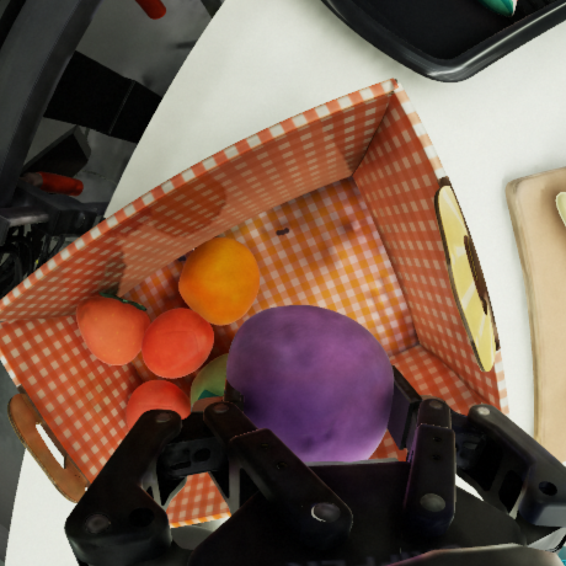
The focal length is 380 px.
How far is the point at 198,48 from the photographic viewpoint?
0.767 feet

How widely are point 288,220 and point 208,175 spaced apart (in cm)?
9.4

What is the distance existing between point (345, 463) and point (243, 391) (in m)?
0.049

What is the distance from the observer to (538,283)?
0.769ft

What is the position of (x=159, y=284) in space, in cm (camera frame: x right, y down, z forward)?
(-8.9, 0.0, 26.4)

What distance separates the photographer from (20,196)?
0.717 feet

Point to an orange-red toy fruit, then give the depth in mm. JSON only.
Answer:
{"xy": [108, 334], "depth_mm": 218}

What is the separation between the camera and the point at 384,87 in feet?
0.476

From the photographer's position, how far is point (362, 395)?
129 mm

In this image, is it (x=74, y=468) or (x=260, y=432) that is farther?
(x=74, y=468)

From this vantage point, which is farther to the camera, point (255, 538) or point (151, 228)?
point (151, 228)

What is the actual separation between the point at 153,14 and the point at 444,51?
26.6cm

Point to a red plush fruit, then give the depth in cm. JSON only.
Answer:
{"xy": [170, 337], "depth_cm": 21.5}

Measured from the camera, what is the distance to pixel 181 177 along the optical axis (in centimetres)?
15.8

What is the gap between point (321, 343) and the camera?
131 mm

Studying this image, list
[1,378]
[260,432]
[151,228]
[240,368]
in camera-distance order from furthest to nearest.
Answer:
[1,378] > [151,228] > [240,368] > [260,432]

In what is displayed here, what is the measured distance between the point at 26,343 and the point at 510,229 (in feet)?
1.131

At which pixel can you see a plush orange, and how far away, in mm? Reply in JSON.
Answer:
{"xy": [215, 279], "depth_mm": 211}

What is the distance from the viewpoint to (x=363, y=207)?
242 millimetres

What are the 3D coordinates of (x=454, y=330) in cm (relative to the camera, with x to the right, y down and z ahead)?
(9.6, 2.3, 19.6)
